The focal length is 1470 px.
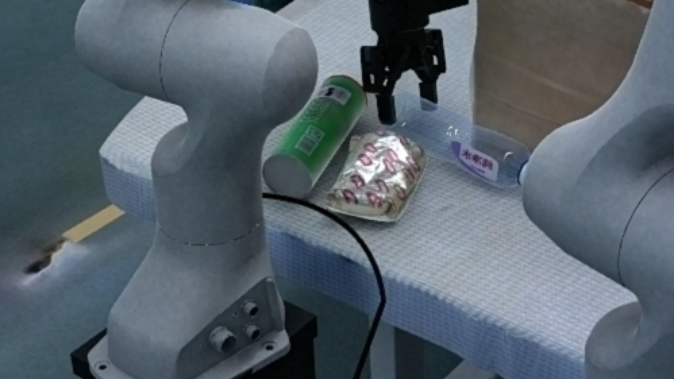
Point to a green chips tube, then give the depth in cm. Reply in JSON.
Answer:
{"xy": [303, 166], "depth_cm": 178.5}

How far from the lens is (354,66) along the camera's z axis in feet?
6.86

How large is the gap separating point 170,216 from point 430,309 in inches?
13.89

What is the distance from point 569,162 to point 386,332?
3.717 ft

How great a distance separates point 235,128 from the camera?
137.4 cm

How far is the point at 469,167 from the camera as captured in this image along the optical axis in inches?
71.81

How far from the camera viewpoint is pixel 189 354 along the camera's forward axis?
1.48m

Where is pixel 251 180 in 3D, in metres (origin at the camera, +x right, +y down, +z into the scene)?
(-0.084, -0.009, 1.460)

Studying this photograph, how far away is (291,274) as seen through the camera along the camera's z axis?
1.80 m

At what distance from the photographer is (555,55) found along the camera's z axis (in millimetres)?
1739

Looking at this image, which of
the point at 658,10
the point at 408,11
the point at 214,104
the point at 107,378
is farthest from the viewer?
the point at 408,11

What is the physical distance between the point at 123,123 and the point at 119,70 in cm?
58.9

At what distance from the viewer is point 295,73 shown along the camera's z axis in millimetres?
1337

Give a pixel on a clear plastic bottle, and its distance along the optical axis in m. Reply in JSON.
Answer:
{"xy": [466, 150], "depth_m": 1.818}

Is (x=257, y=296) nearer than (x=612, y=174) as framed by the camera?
No

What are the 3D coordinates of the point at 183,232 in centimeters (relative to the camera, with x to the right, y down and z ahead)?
(-15.4, 4.3, 147.3)

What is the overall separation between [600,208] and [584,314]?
509mm

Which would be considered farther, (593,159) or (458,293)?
(458,293)

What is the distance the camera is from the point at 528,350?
5.226ft
